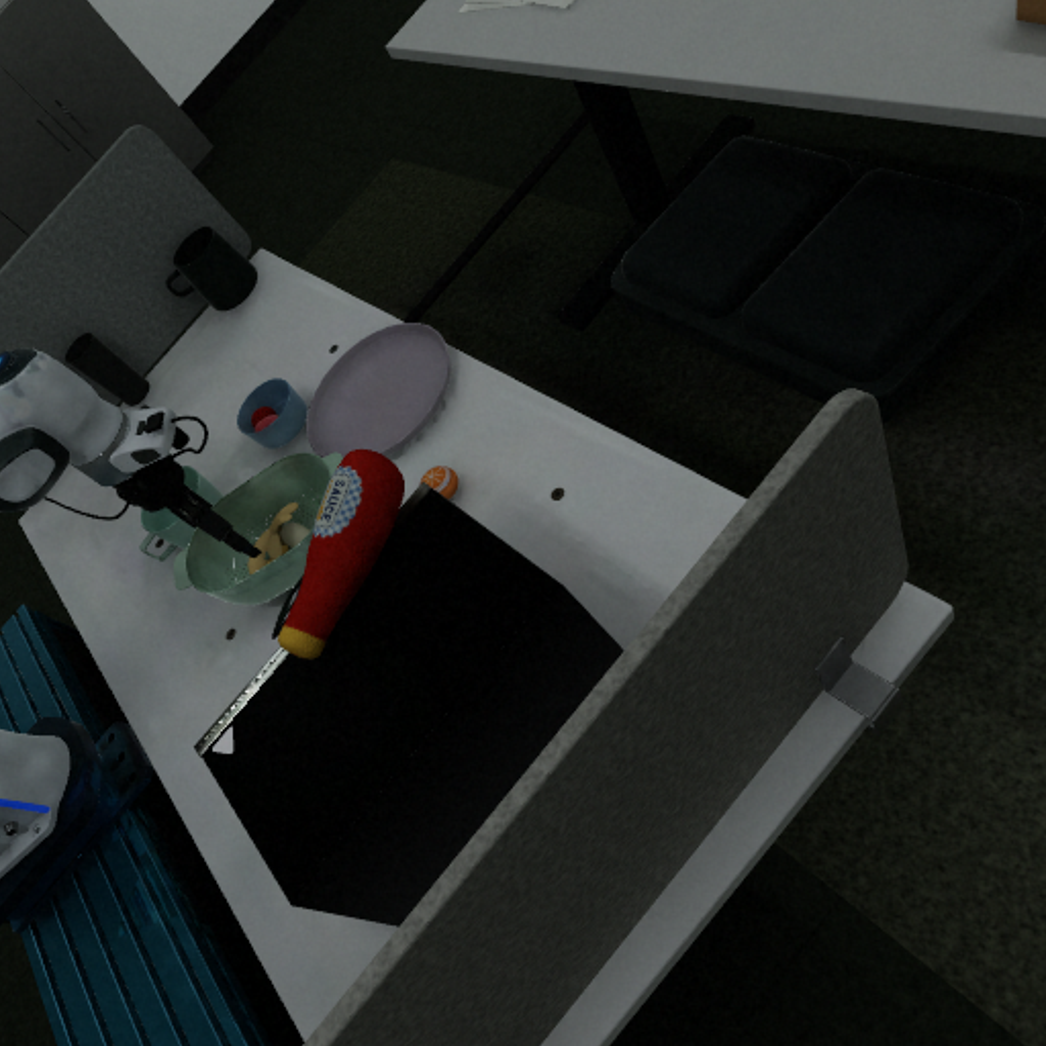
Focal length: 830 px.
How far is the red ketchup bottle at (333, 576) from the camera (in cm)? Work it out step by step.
Real size ≈ 21.8 cm
Edges: (303, 657), (380, 453)
Size in the image = √((380 − 303)² + (657 − 453)²) = 218 px
Distance from the camera = focal length × real size ÷ size in the image = 830 × 21.8 ÷ 218 = 83.0 cm
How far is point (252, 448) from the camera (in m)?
1.444
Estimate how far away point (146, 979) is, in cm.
103.1
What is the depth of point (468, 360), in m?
1.275
